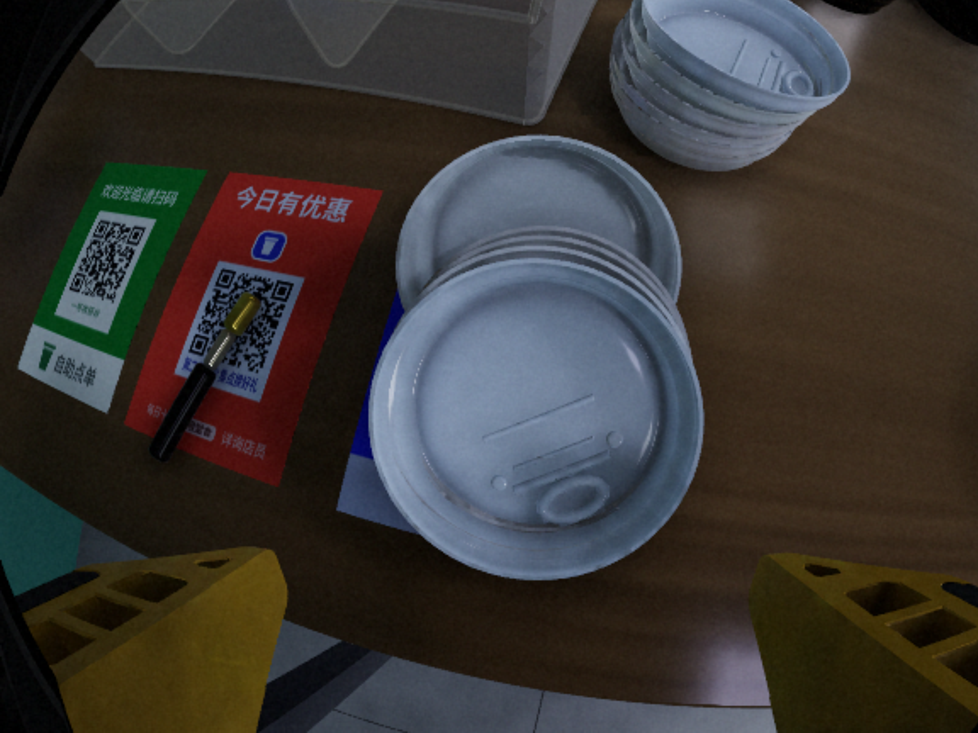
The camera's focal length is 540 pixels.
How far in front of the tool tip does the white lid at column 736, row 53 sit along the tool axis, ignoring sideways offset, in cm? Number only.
13.6
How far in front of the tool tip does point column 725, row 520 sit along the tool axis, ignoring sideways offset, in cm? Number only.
6.2
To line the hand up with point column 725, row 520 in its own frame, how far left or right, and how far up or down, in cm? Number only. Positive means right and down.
(6.7, 3.9)
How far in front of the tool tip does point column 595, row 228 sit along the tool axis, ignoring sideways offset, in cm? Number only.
9.3
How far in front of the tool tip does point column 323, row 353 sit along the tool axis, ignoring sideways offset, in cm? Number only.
9.9
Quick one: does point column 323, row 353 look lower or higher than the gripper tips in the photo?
Higher
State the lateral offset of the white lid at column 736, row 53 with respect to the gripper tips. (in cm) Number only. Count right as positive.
8.3
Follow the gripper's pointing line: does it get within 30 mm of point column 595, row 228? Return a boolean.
False
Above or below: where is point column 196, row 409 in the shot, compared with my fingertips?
Above
